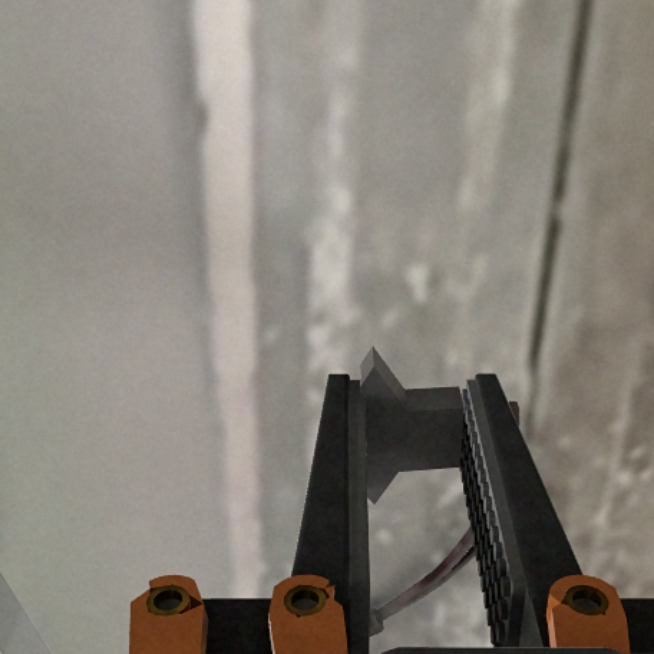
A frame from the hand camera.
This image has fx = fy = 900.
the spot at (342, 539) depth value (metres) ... 0.143
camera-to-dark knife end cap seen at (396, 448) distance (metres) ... 0.190
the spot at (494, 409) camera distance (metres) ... 0.177
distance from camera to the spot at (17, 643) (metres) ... 0.246
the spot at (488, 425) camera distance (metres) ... 0.173
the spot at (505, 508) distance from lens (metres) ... 0.151
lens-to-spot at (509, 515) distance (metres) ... 0.149
